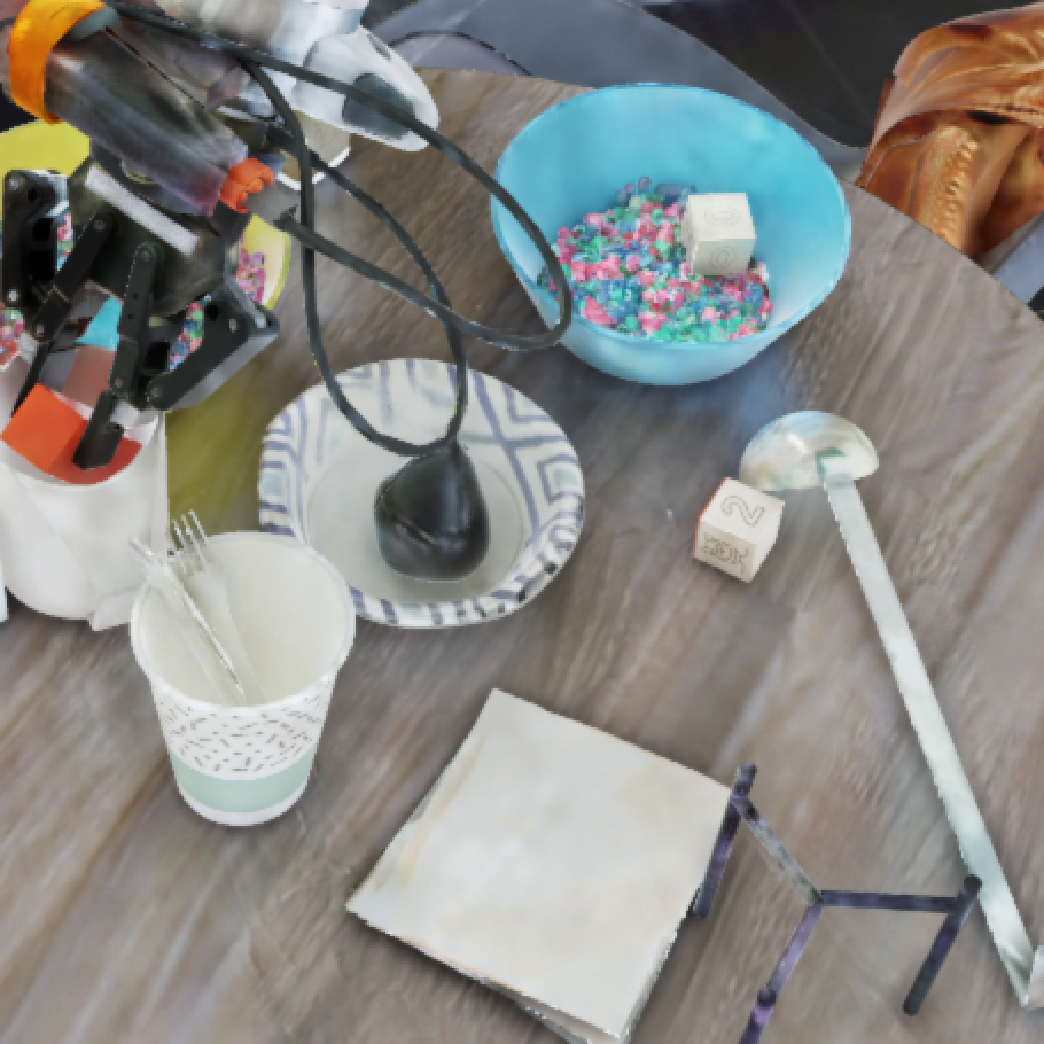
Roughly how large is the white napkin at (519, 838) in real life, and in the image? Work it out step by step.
Real span: about 12.6 cm
Endpoints: (433, 787), (676, 933)
Span in the image = sqrt((676 - 433)^2 + (933 - 787)^2) = 283 px
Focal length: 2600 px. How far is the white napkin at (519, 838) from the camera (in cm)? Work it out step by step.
Distance = focal length * real span / span in the image = 2600 * 12.6 / 283 = 115.8 cm
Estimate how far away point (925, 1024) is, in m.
1.08
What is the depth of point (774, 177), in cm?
131.3
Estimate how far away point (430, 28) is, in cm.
236.6
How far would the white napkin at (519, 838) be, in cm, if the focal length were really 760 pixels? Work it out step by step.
Distance = focal length * real span / span in the image = 760 * 12.6 / 283 = 33.8 cm
